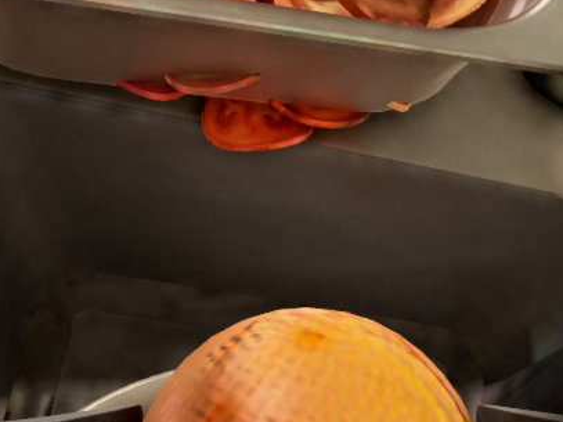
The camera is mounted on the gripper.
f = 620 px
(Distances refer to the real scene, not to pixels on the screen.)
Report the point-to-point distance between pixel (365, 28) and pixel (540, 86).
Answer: Around 17.8 cm
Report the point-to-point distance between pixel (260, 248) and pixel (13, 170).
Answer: Around 16.7 cm
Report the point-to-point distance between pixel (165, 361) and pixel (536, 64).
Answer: Around 35.8 cm
